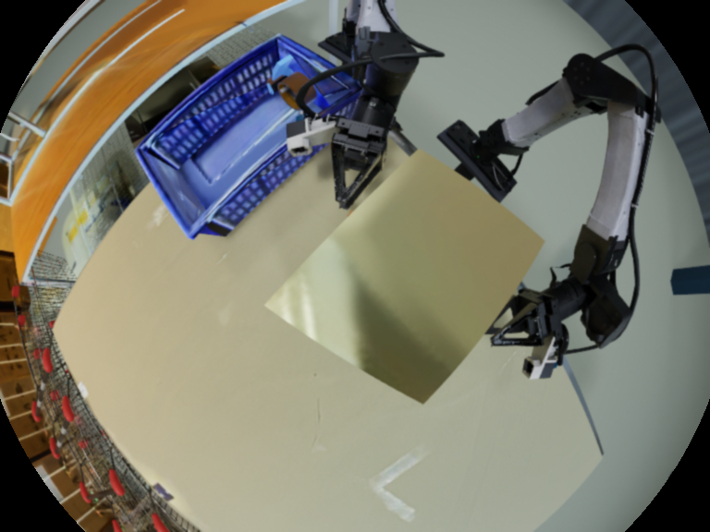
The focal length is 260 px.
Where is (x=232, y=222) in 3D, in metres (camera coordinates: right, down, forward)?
(-0.251, -0.090, 0.490)

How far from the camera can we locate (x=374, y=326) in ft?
0.969

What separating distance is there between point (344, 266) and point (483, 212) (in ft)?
0.652

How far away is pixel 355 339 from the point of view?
11.52 inches

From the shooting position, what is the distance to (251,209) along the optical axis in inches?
20.53

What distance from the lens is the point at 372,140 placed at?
30.5 cm

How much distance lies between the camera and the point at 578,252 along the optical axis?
0.903 feet

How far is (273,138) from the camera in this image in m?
0.541

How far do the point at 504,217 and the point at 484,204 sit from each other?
35mm

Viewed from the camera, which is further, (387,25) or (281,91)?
(281,91)

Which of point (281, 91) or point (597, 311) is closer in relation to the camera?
point (597, 311)

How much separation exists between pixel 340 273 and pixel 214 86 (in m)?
0.513

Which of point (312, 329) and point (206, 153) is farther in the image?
point (206, 153)

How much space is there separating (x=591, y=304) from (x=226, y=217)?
632mm

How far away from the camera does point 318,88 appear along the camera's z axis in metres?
0.495

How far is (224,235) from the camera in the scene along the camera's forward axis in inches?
19.98

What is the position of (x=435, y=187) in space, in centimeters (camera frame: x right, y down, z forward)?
(10.4, -10.2, 31.6)
